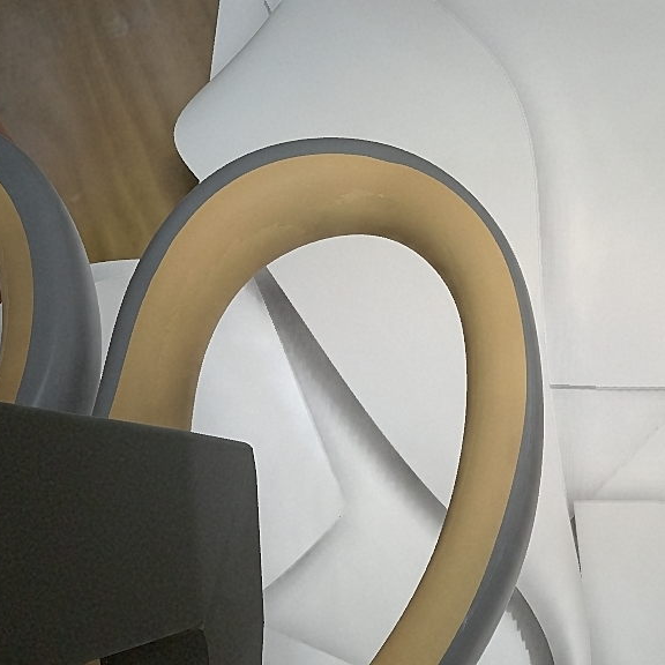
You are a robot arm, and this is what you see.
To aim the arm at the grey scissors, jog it 2 centimeters to the left and 2 centimeters up.
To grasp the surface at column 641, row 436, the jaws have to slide right.
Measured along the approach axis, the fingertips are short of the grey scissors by 4 centimeters.
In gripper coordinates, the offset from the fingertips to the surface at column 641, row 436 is 3 centimeters to the right, 7 centimeters down and 23 centimeters forward.
